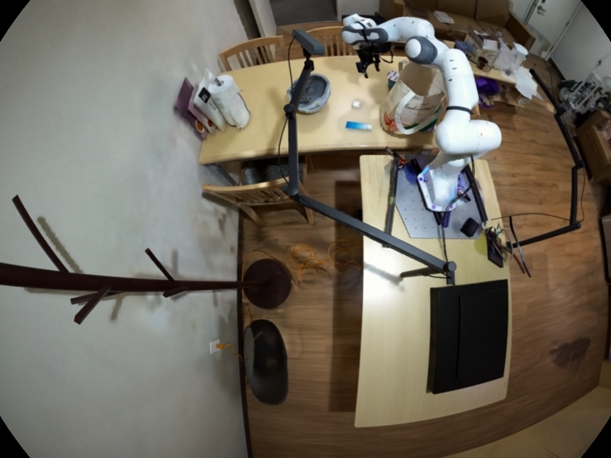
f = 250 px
For this image, determine the depth of the chair at (278, 40).

~136.3 cm.

How far off is the spot at pixel (397, 409) from whoever took this picture?

~80.3 cm.

Depth check: is the spot at pixel (122, 260) in front of the spot at pixel (363, 230) from the camera's point of view? (yes/no)

No.

Need to know if the spot at pixel (505, 62) is further from the camera than the spot at pixel (432, 356). (yes/no)

Yes.

How far back from the lens is the spot at pixel (133, 61)?

~67.1 cm.

Guess how far the spot at pixel (164, 211) is from the lens.

~98.7 cm.

